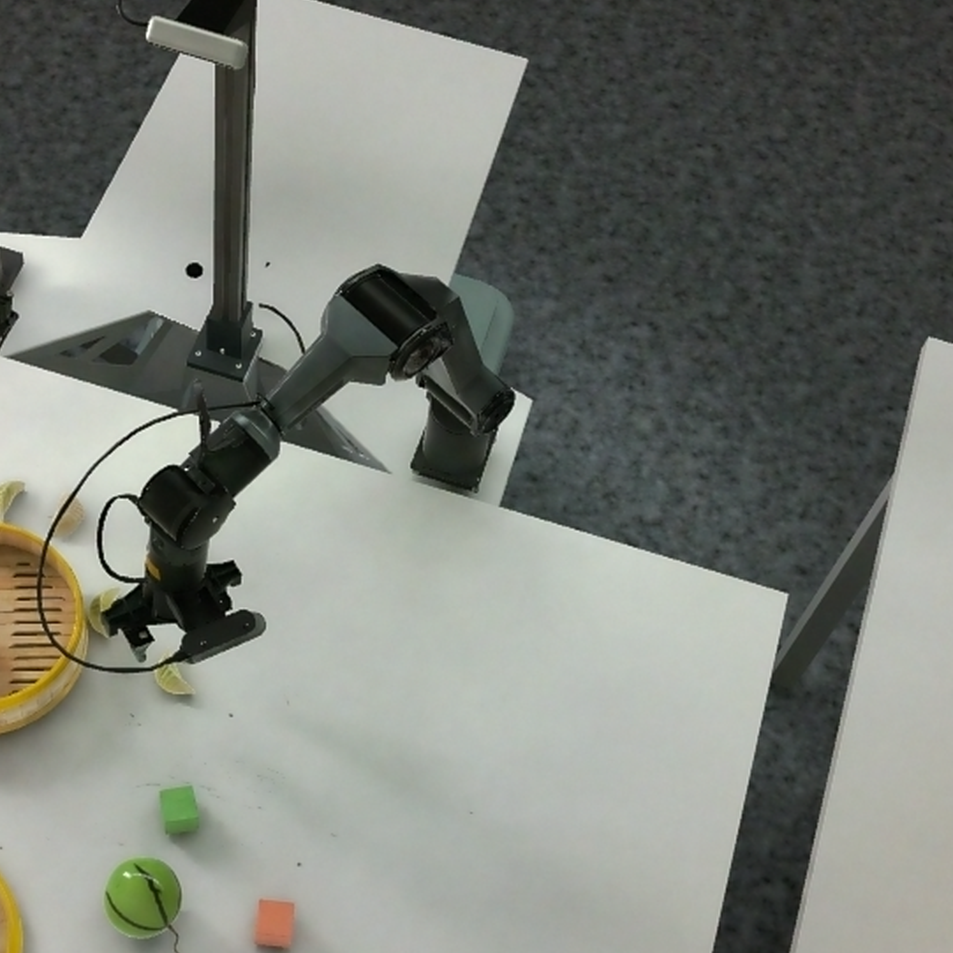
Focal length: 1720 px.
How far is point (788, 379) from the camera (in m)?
2.968
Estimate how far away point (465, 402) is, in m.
1.783
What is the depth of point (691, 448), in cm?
288.8
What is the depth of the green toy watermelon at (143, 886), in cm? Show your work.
True size ≈ 7.5 cm
Opposite edges: (140, 938), (145, 858)
Size in the image = sqrt((145 - 140)^2 + (938 - 858)^2) = 80 px
Depth = focal length * true size / size in the image = 1720 * 7.5 / 80 = 161.2 cm
